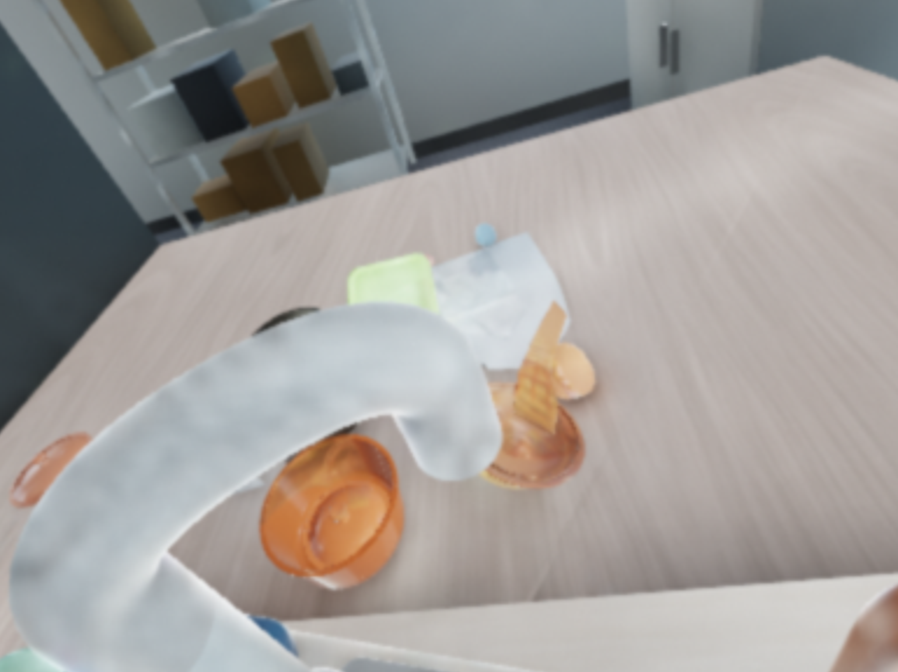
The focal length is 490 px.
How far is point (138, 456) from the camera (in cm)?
6.2
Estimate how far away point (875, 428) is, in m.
0.28
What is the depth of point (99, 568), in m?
0.06
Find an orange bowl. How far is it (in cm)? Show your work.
Position in the image: (323, 472)
Edge pixels: (275, 479), (398, 540)
Apparent size = √((398 - 275)² + (540 - 479)²) = 137 px
Real size ≈ 9.3 cm
Distance = focal length × real size / apparent size = 490 × 9.3 / 137 = 33.3 cm
